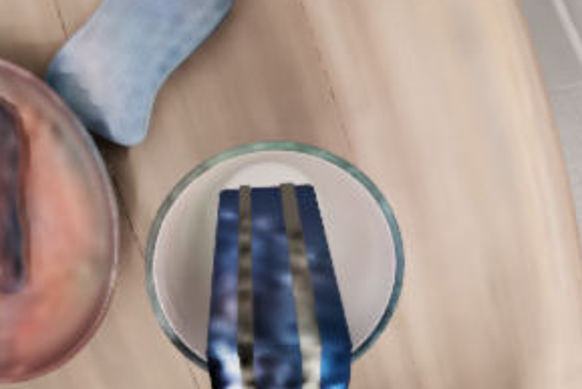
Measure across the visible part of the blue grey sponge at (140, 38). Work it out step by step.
Real size ≈ 6.1 cm
Edge pixels: (96, 11), (181, 64)
Size in pixels = sqrt((181 - 96)^2 + (64 - 11)^2) = 100 px
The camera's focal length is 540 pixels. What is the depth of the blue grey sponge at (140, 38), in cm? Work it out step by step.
Depth = focal length * real size / size in pixels = 540 * 6.1 / 100 = 32.9 cm
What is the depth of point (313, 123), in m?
0.33
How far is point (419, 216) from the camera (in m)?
0.34
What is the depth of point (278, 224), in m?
0.28
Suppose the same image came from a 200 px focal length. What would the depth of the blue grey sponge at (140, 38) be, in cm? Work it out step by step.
Depth = focal length * real size / size in pixels = 200 * 6.1 / 100 = 12.2 cm
